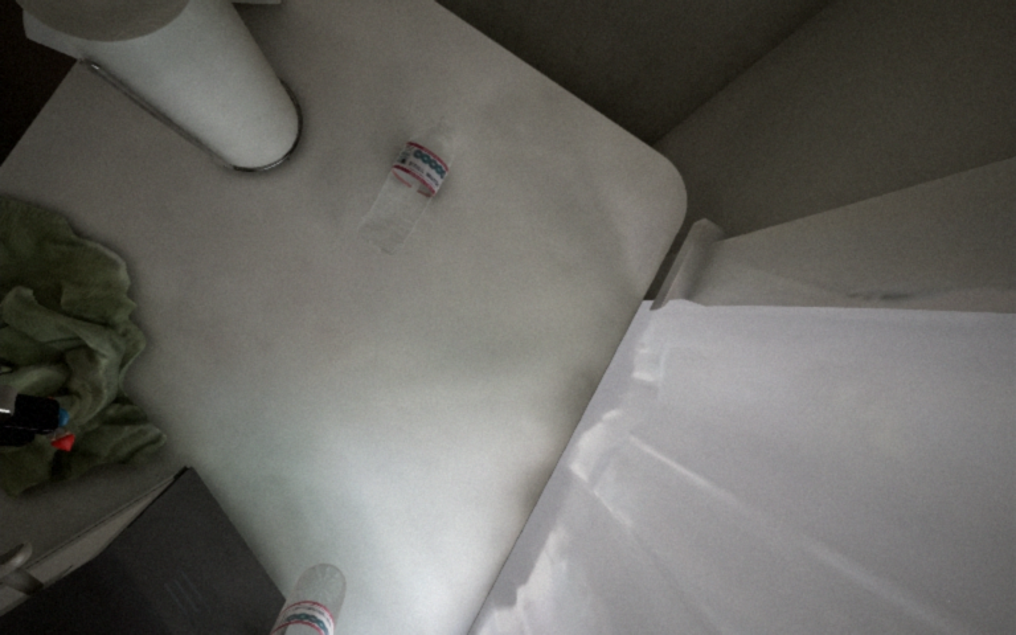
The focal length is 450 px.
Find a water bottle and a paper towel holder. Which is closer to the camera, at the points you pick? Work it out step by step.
Water bottle: at (377, 225), depth ≈ 56.6 cm
Paper towel holder: at (126, 93), depth ≈ 38.7 cm
Compare the depths: 38.7 < 56.6
Closer to the camera: paper towel holder
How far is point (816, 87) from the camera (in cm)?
71.2
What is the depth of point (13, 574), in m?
0.368
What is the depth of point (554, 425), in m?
0.656
